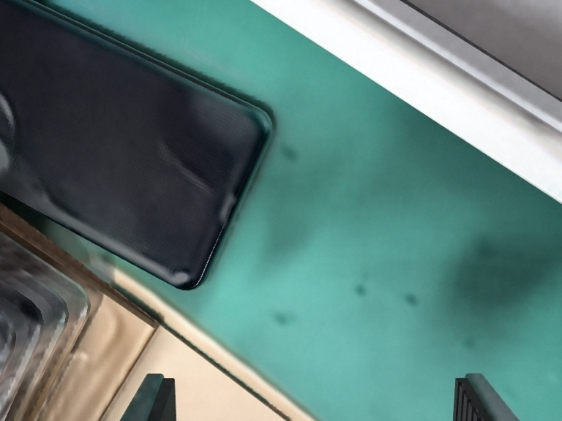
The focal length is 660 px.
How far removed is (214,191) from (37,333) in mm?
80

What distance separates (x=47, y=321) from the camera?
234mm

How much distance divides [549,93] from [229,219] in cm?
12.3

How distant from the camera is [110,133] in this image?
0.846 feet

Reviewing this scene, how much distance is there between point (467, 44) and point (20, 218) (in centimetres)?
19.0

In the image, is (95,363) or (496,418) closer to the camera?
(496,418)

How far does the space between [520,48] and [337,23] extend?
0.127 meters

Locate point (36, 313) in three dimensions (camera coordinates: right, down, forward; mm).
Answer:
(-82, 35, 221)

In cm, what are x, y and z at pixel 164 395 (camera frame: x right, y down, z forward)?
(-2.9, 4.5, 16.1)

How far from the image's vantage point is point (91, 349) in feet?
0.874

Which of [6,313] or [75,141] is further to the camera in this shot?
[75,141]

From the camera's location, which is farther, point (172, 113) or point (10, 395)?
point (172, 113)

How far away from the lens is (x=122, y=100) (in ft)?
0.839

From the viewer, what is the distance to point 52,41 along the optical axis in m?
0.261

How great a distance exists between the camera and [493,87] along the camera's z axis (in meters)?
0.126

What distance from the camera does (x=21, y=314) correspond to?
0.221 meters

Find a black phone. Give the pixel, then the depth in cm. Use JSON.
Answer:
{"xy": [156, 143], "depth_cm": 25.4}

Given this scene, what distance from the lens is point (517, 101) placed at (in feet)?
0.418
